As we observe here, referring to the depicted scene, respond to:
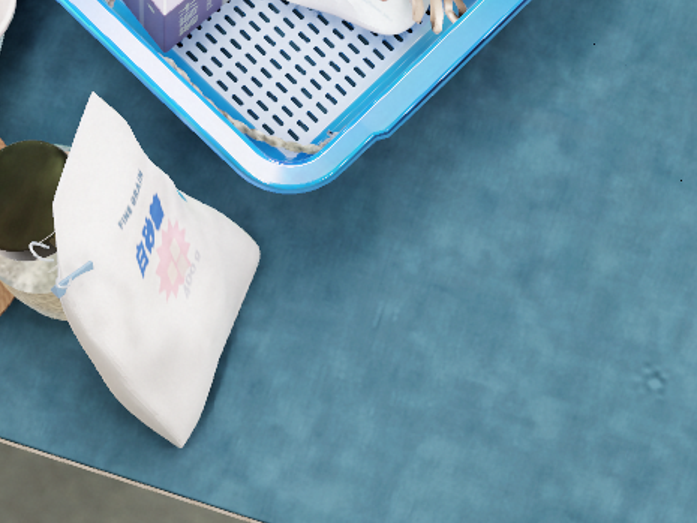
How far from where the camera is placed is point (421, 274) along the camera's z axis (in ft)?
10.054

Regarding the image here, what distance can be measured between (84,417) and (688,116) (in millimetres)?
378

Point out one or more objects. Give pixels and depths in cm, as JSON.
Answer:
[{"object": "white bag", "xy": [165, 246], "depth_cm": 296.8}, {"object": "blue basket", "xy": [381, 98], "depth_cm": 298.2}]

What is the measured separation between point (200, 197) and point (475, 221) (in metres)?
0.153

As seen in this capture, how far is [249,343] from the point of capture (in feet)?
10.007

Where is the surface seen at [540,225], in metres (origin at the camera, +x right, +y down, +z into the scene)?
(0.106, -0.020, 3.075)

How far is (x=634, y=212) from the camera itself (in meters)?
3.078

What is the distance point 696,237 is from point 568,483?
159mm

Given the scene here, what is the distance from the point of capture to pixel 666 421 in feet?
9.986

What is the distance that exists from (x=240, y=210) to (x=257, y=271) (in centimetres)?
3.7

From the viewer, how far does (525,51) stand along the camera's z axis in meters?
3.104

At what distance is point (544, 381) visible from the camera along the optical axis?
10.002ft

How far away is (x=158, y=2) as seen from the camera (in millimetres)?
3034

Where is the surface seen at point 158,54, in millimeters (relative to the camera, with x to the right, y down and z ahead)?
(-102, -111, 2987)

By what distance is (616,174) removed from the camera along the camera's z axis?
10.119 ft
